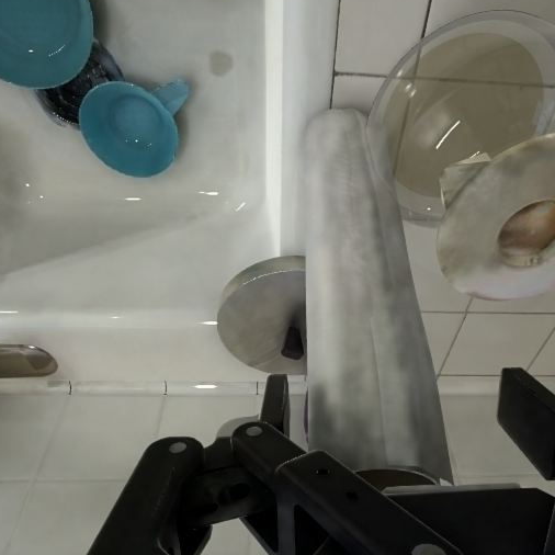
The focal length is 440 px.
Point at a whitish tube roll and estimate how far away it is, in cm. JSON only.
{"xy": [346, 314], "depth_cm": 17.6}
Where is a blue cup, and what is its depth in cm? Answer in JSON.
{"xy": [133, 127], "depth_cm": 51.0}
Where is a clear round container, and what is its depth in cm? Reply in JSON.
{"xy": [548, 123], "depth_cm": 21.3}
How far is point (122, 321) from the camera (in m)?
0.47
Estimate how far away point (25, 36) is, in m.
0.44
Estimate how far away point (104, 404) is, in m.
0.53
